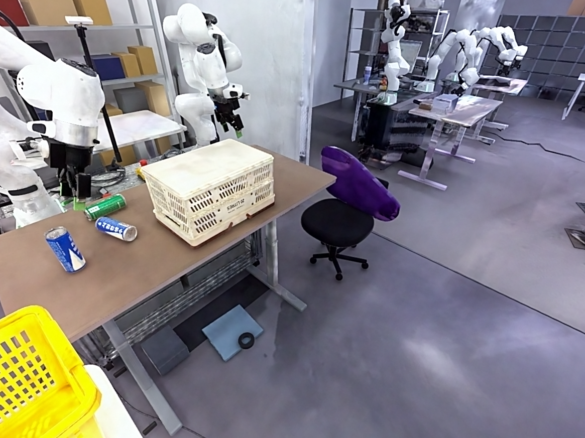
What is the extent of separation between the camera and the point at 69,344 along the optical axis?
43.7 centimetres

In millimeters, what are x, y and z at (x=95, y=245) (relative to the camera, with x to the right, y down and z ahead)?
(-645, 87, 931)

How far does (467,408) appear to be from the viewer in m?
1.346

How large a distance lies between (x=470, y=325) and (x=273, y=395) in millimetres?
1239

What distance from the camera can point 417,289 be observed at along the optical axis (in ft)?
6.317

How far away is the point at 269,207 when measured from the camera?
1.128m

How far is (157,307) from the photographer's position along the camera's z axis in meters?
1.591

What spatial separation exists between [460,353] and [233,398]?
1248mm

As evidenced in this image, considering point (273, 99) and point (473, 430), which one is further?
point (273, 99)

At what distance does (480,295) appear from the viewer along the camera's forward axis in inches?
74.54

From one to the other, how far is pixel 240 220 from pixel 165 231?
0.854 feet

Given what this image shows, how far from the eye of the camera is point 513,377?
1.465 metres

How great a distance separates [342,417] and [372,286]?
84.8cm

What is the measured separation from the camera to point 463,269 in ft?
6.853

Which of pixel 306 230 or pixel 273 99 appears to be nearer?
pixel 306 230

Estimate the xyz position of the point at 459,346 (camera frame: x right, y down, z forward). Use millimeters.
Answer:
(954, 729, 1596)
